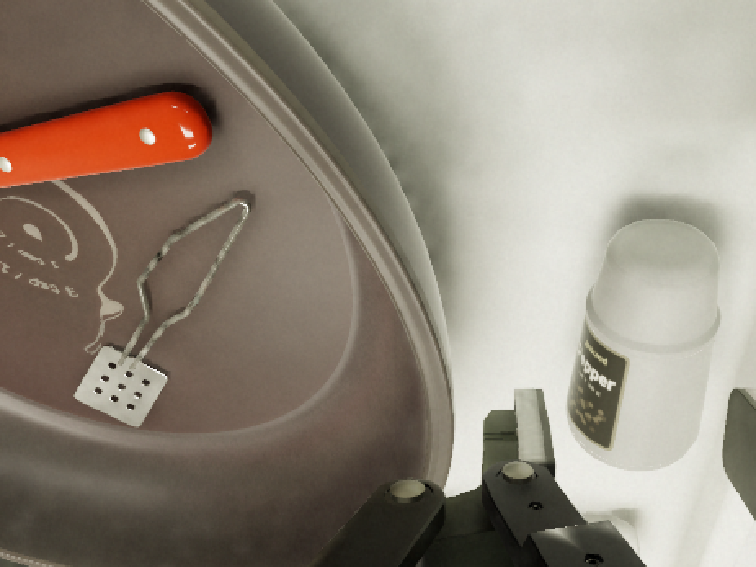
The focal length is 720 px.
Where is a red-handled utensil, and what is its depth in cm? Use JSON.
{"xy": [168, 121], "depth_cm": 18.8}
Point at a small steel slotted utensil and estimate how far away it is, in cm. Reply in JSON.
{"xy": [111, 389], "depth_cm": 29.5}
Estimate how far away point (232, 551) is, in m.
0.31
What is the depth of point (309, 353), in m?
0.27
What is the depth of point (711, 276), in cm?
18.0
